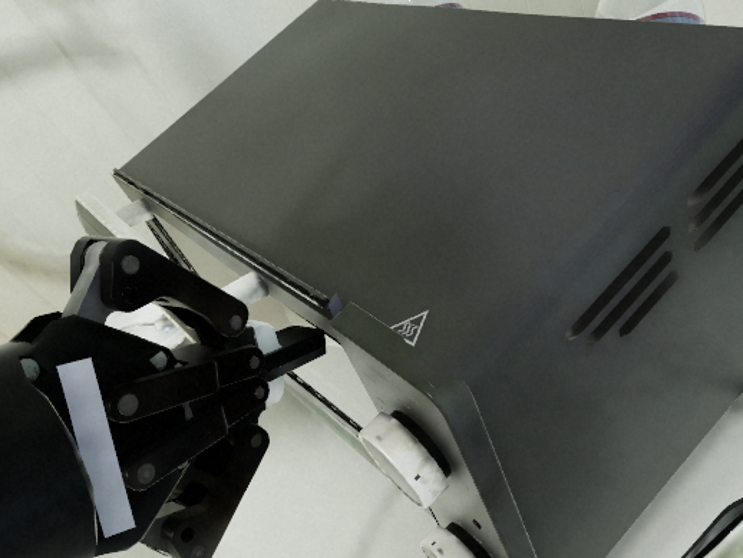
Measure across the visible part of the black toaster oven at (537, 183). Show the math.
Physical span: about 30.4 cm
Opposite edges: (315, 414), (692, 23)
Span in the image = sqrt((692 - 315)^2 + (414 - 23)^2) = 543 px
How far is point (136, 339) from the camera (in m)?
0.230
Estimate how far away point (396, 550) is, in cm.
44.2
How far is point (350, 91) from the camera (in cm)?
39.5
